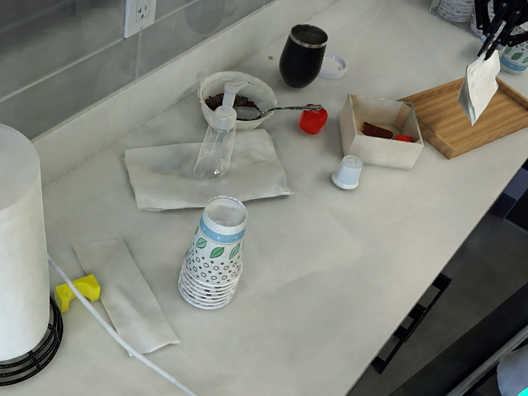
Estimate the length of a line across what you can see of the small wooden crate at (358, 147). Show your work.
Physical size ≈ 16.1 cm
Edges: (339, 125), (421, 137)
Size in pixels = √((421 − 339)² + (137 − 125)²) = 83 px
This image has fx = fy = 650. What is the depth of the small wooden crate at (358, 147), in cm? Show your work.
Depth = focal length × physical size / size in pixels = 650 × 16.1 / 83 = 126.1 cm
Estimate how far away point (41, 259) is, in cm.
75.0
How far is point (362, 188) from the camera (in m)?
1.206
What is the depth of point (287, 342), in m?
0.966
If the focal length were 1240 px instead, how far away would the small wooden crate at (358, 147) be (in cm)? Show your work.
Depth = focal length × physical size / size in pixels = 1240 × 16.1 / 83 = 240.5 cm
